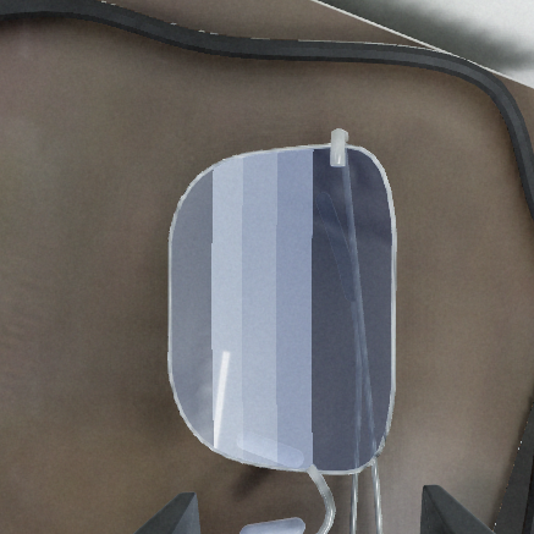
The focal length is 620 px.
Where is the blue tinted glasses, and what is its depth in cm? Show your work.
Position in the image: (243, 384)
Edges: (196, 438), (387, 438)
Size in pixels = 387 - 196 = 191 px
Physical size: about 3.6 cm
Depth = focal length * physical size / size in pixels = 620 * 3.6 / 191 = 11.7 cm
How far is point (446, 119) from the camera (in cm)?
13.0
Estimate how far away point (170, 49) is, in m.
0.116
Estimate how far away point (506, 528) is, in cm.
65.4
